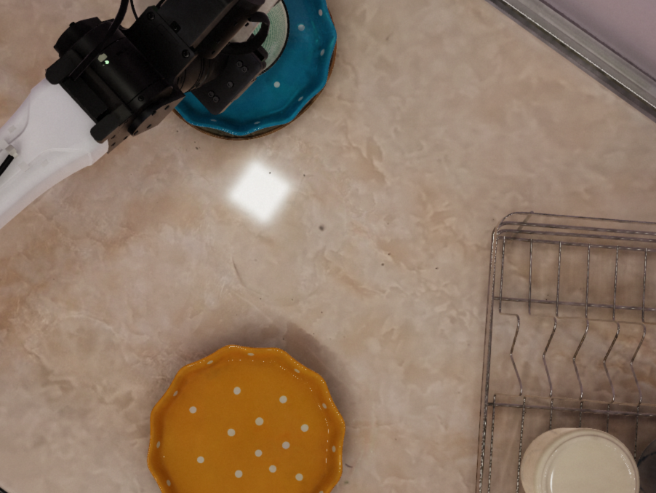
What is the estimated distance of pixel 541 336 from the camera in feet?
4.23

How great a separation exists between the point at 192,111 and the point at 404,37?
0.785 feet

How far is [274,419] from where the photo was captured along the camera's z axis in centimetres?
123.6

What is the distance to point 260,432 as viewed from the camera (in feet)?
4.05

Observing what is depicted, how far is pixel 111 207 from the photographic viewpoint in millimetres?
1266

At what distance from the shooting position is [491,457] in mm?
1245

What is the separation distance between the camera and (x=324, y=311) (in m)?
1.27

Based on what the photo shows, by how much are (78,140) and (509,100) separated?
0.58m

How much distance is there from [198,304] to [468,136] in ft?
1.09

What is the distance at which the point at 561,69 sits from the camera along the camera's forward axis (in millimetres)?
1308

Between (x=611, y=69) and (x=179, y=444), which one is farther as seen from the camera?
(x=611, y=69)

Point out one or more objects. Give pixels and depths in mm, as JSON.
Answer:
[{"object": "cream mug", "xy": [568, 462], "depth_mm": 1167}, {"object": "orange dotted plate", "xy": [276, 446], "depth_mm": 1236}, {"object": "metal wire dish rack", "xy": [492, 257], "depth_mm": 1183}]

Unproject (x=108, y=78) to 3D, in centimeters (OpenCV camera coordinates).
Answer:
(-15.6, -11.9, 87.4)

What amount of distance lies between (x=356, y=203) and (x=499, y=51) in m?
0.22

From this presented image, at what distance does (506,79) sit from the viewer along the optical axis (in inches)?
51.30

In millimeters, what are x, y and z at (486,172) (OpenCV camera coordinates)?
(167, -78, 1295)
